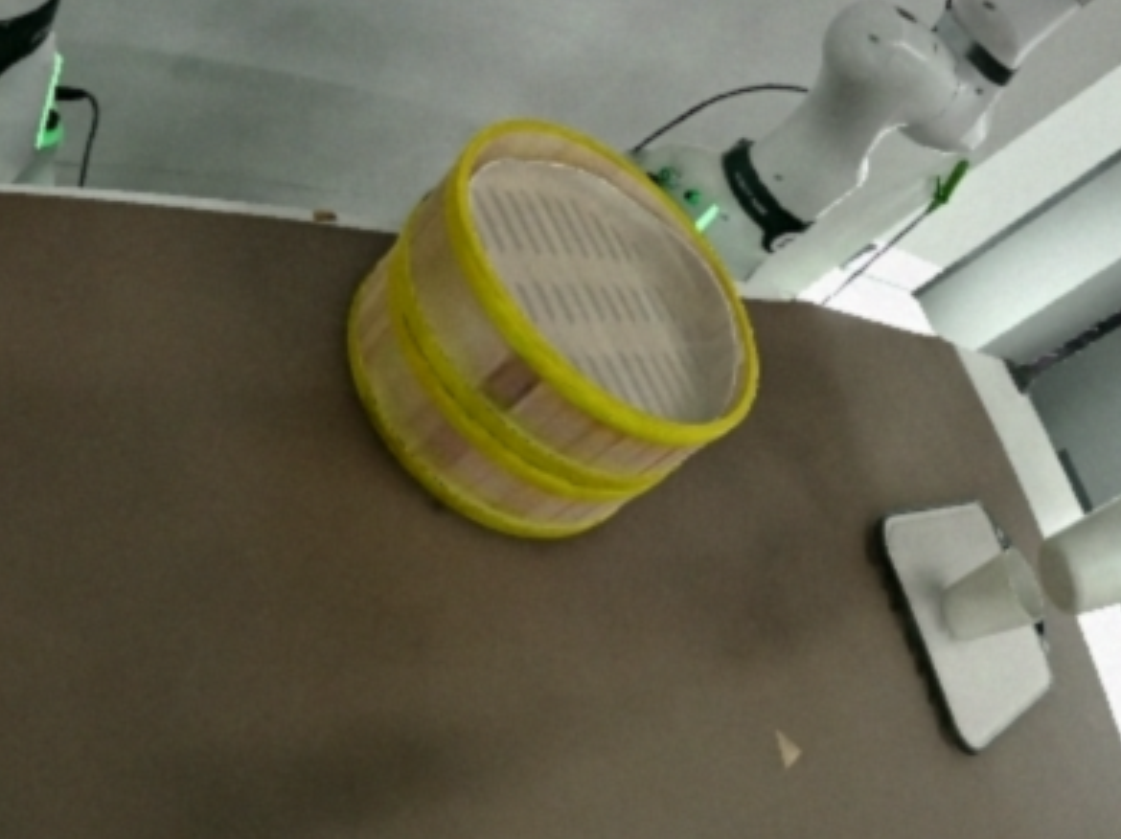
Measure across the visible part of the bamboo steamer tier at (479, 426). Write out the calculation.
Physical span ≈ 19.3 cm
Endpoints: (351, 307), (588, 528)
Apparent span = √((588 − 351)² + (528 − 307)²) = 324 px
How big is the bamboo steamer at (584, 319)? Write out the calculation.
Physical span ≈ 19.5 cm
Endpoints: (442, 178), (707, 442)
Apparent span = √((707 − 442)² + (442 − 178)²) = 374 px
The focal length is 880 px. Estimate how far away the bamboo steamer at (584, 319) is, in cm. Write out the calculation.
Depth = focal length × physical span ÷ apparent span = 880 × 19.5 ÷ 374 = 45.9 cm
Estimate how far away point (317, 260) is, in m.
0.506
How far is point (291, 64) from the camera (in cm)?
105.0
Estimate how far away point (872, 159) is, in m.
1.823
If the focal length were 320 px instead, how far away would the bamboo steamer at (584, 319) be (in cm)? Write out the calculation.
Depth = focal length × physical span ÷ apparent span = 320 × 19.5 ÷ 374 = 16.7 cm
